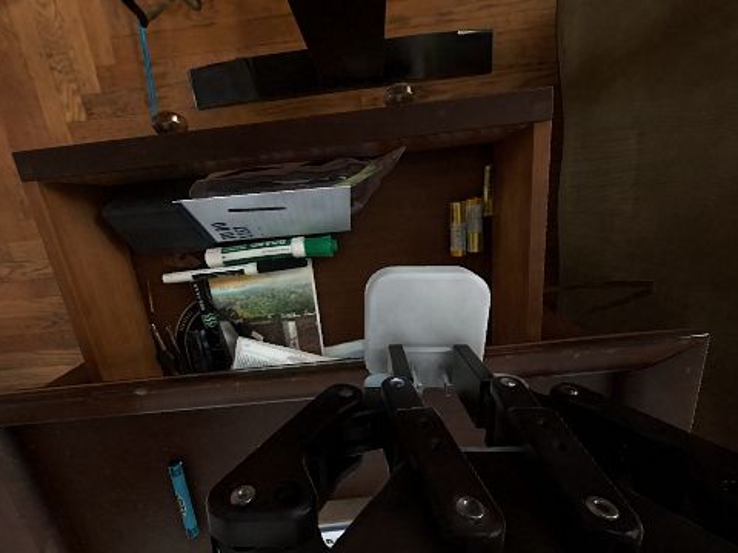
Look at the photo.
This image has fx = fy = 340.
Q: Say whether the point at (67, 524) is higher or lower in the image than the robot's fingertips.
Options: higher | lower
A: lower
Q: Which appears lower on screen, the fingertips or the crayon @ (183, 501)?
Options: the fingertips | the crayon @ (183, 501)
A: the crayon @ (183, 501)
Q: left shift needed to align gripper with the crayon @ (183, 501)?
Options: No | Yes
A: Yes
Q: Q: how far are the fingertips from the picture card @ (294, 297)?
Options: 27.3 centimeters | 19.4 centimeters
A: 19.4 centimeters
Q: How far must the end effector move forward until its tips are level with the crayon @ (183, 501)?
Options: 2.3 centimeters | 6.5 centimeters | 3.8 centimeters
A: 6.5 centimeters
